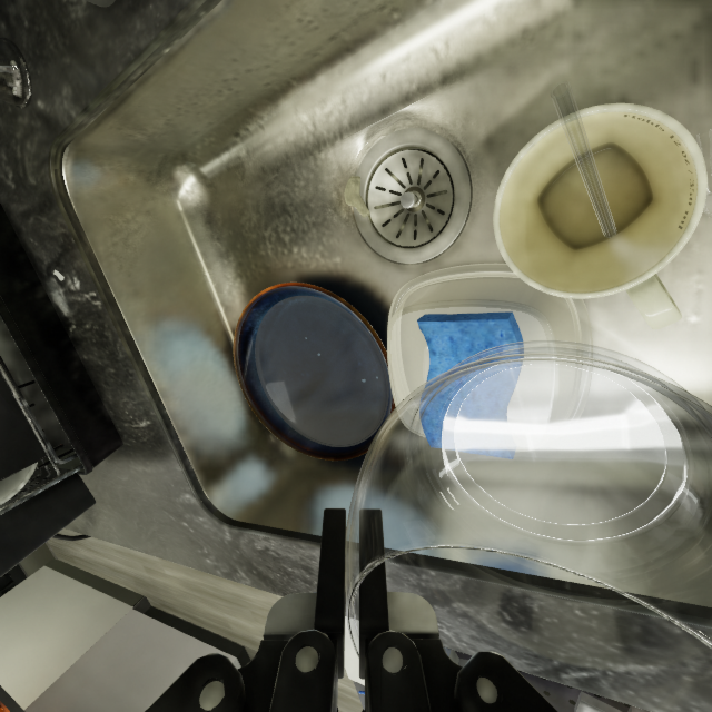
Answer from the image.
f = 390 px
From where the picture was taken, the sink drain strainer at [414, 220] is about 37.5 centimetres away.
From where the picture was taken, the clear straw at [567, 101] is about 16.9 centimetres away.
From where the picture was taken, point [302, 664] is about 8.1 centimetres away.
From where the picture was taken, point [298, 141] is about 37.5 centimetres away.
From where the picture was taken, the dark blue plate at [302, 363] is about 45.7 centimetres away.
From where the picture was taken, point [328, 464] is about 49.6 centimetres away.
